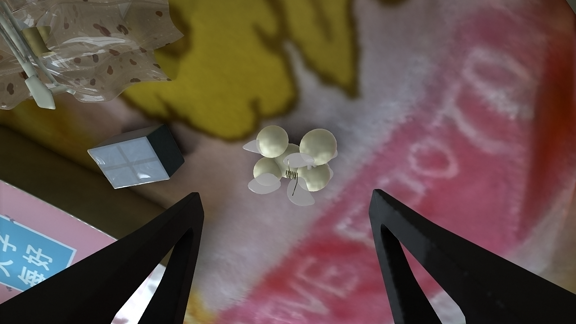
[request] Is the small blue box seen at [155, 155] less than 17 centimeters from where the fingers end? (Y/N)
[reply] Y
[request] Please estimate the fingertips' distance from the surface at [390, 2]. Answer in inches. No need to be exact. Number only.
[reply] 5
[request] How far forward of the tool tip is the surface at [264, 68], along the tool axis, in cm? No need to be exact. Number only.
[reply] 7
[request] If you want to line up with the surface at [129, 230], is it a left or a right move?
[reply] left
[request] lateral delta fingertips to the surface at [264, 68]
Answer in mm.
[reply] left by 11
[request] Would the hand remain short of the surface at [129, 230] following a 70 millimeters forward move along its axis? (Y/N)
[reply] N
